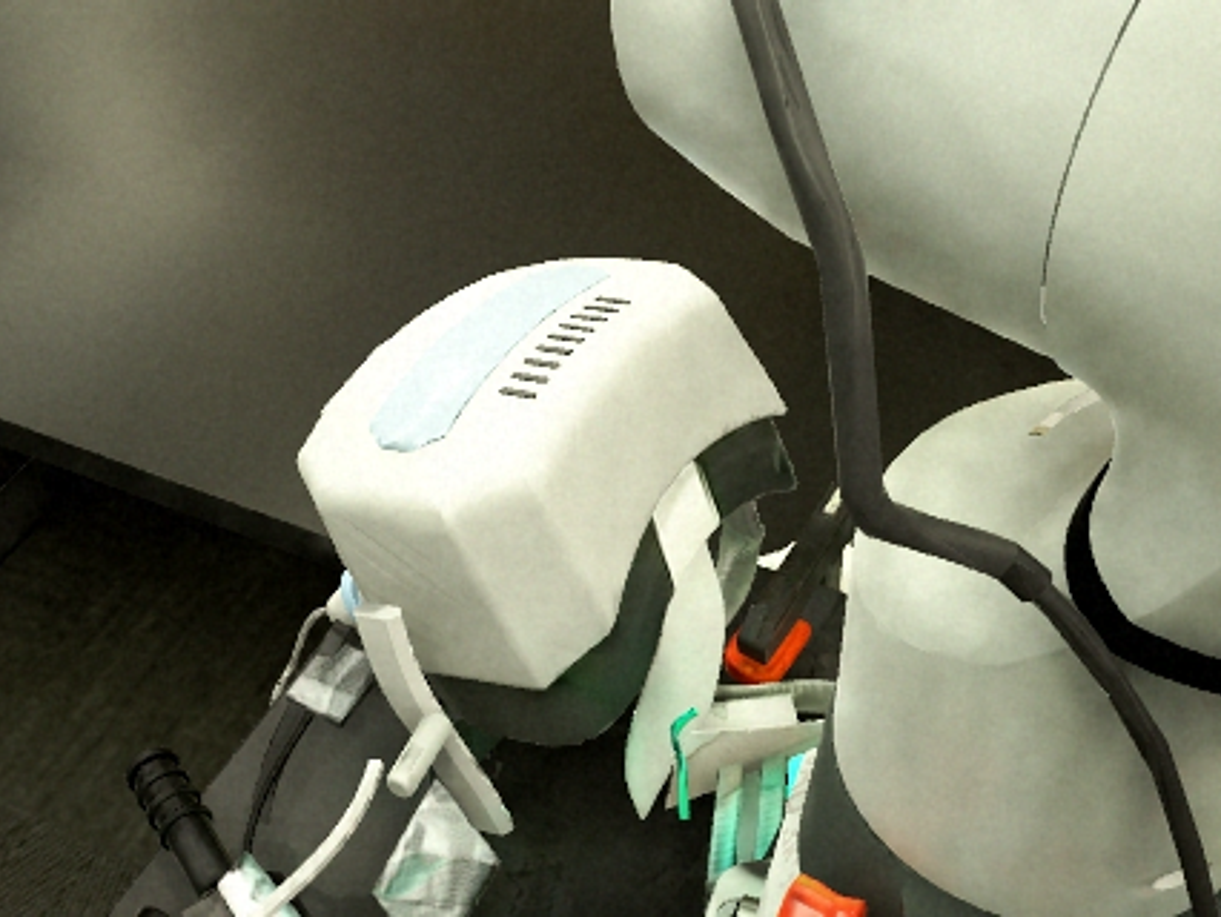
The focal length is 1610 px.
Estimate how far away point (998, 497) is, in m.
0.35
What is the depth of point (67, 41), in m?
1.48
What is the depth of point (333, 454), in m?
0.51
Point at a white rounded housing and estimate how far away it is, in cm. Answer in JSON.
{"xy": [554, 425], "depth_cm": 49.0}
